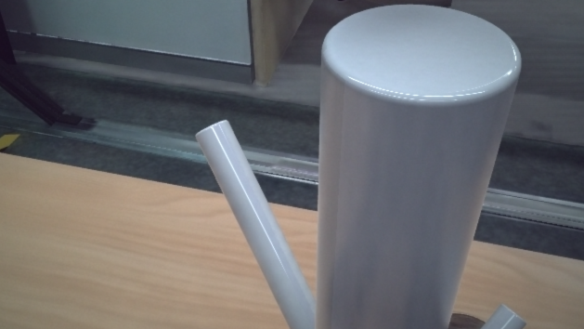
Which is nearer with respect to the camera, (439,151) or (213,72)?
(439,151)

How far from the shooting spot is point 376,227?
2.52 inches

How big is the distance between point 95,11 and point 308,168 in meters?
0.789

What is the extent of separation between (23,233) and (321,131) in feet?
1.233

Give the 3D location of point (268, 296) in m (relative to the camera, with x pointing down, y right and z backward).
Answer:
(0.080, -0.014, -0.348)

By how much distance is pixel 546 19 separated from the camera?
1865mm

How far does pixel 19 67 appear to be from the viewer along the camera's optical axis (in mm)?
1687

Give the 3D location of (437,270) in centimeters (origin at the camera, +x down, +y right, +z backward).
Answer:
(1.3, 1.7, -6.9)

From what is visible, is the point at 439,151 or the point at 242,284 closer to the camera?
the point at 439,151

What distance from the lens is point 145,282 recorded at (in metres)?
0.356

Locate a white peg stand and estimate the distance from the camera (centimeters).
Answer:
[413,103], 5.3 centimeters

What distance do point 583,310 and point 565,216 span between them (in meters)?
0.915

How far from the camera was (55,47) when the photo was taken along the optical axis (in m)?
1.721

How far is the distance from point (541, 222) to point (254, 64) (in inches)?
31.90

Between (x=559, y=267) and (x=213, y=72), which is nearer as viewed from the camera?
(x=559, y=267)

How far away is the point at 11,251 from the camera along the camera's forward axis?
1.232ft

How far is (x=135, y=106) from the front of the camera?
152.8 centimetres

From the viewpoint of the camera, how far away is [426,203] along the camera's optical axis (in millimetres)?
60
